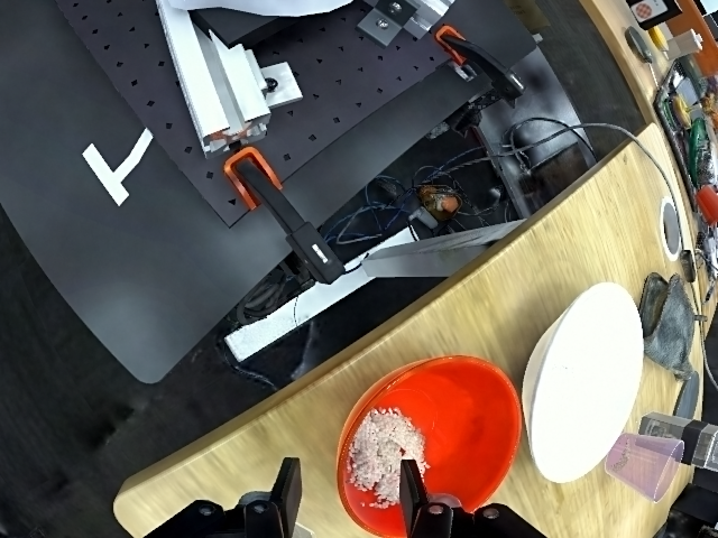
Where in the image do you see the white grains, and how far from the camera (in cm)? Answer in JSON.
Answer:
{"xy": [415, 446], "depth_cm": 19.4}

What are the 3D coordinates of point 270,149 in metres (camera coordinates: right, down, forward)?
(-0.063, -0.085, 0.231)

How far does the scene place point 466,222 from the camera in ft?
3.794

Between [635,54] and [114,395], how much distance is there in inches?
64.09

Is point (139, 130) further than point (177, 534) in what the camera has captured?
Yes

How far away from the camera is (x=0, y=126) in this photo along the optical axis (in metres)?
0.156

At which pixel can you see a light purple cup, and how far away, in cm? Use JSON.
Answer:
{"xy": [623, 463], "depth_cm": 26.0}

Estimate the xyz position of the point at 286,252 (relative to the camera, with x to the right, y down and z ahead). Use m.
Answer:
(-0.053, -0.012, 0.247)

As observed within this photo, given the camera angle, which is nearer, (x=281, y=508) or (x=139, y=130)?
(x=281, y=508)

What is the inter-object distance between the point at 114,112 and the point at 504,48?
0.420 metres

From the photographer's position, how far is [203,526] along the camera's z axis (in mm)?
81

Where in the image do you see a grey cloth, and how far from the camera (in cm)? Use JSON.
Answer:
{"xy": [662, 348], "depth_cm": 30.7}

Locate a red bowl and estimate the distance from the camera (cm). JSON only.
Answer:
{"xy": [475, 455], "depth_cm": 18.7}

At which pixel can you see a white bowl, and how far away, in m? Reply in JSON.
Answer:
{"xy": [607, 393], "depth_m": 0.243}

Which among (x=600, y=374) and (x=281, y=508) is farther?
(x=600, y=374)

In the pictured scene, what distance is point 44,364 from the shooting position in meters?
0.704

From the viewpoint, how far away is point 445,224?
1.092 metres

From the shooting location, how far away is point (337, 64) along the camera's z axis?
0.249 m

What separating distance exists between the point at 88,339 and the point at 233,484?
923 mm

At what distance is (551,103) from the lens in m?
1.293

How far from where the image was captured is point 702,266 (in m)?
0.587

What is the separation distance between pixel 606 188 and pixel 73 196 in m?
0.474
